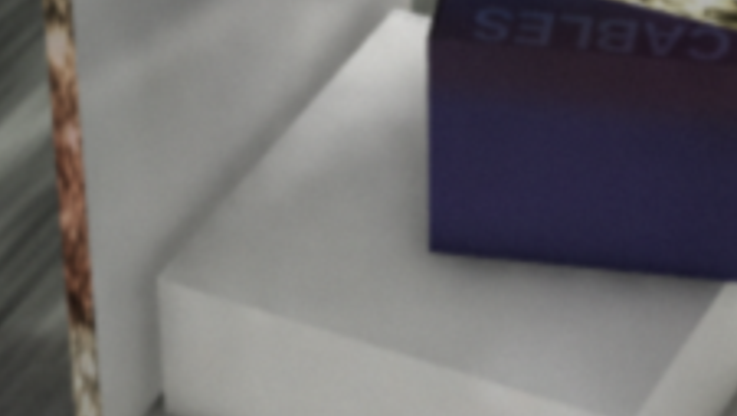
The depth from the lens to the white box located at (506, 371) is 140 cm.
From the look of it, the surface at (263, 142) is 153 cm from the camera.
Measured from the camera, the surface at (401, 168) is 151 cm away.
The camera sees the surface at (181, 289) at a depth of 145 cm.
